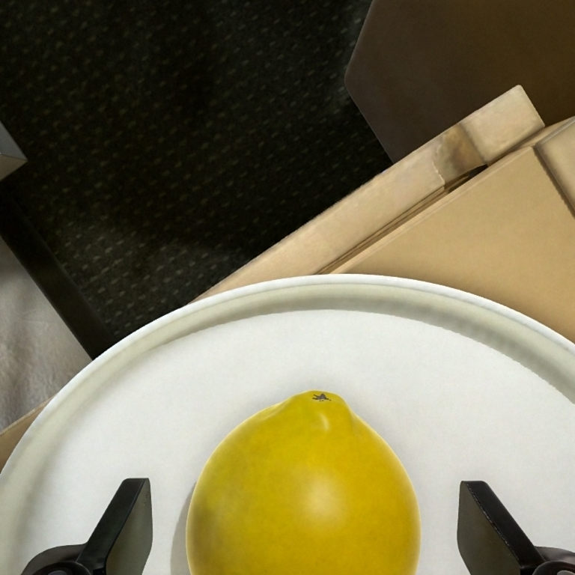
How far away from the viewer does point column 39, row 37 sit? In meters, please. About 0.864 meters
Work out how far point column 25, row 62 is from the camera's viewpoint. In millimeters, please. About 869 millimeters
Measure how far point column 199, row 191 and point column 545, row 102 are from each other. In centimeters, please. About 63.8 centimeters
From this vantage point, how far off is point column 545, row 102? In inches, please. About 13.5 inches
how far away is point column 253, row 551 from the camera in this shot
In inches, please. About 5.0 inches
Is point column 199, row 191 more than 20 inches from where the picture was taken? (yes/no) Yes
